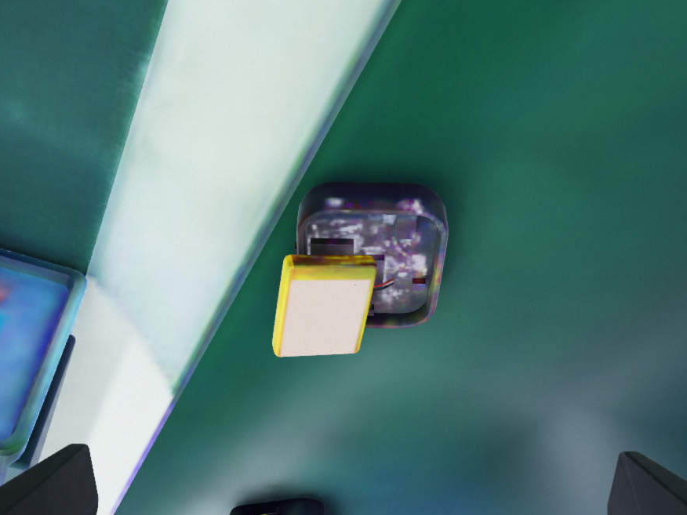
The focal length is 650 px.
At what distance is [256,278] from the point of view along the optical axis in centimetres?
20.9

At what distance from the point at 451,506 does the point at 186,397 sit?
0.152 m

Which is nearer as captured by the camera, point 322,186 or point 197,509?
point 322,186

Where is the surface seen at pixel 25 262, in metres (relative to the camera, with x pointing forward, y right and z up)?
(0.195, -0.096, -0.002)

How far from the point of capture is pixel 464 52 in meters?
0.152

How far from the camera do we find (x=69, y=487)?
4.02 inches

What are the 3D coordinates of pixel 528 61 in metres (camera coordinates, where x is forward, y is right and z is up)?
(0.154, 0.044, 0.047)

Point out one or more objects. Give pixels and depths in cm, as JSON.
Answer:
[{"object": "black circuit board case", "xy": [343, 288], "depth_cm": 18.4}]

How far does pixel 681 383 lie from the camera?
0.819 feet

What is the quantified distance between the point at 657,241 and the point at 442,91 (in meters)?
0.087

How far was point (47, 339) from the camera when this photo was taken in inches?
7.33

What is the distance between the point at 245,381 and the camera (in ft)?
0.824

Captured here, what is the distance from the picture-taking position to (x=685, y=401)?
259mm

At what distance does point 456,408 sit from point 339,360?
57 mm

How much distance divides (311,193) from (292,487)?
0.623 ft

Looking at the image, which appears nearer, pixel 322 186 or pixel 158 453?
pixel 322 186

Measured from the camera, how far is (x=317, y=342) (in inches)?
7.61

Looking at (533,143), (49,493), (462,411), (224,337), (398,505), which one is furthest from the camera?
(398,505)
